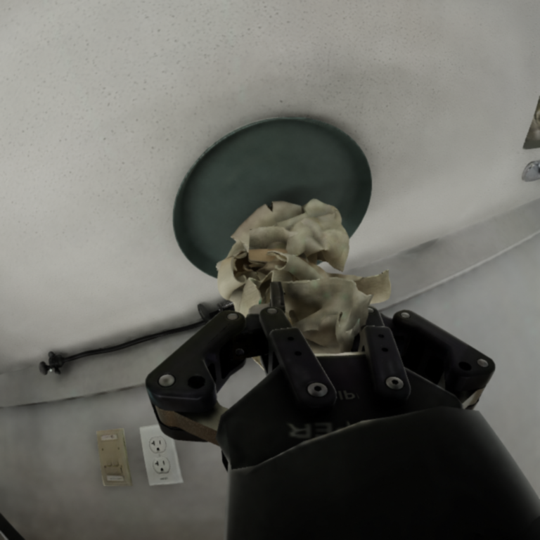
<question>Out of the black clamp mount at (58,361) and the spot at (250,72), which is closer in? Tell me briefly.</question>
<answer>Going with the spot at (250,72).</answer>
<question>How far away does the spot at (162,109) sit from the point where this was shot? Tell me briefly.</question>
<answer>About 8.4 in from the camera.</answer>
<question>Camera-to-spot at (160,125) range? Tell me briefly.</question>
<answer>Looks like 8.9 in.</answer>
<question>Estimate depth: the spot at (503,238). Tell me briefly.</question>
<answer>About 19.8 in from the camera.</answer>
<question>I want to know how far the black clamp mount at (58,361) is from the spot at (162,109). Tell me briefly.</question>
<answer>That's roughly 22.0 in.</answer>
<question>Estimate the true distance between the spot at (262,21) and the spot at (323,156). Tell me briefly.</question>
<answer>6.7 in or so.</answer>
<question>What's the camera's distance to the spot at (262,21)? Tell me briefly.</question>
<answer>It's about 6.8 in away.</answer>
